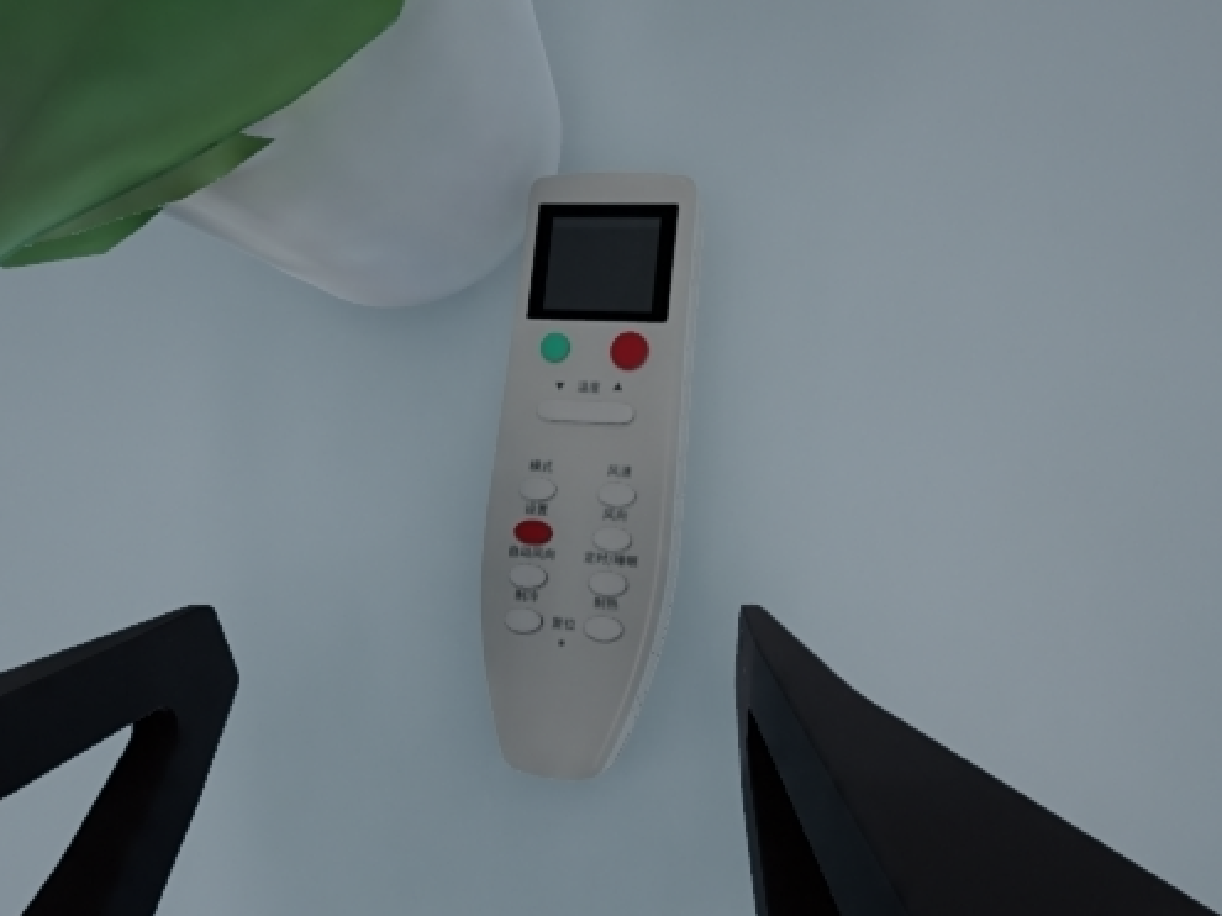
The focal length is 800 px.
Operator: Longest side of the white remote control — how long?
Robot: 129 mm.
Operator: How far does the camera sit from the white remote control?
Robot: 168 mm.
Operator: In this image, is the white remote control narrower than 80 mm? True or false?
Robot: True.
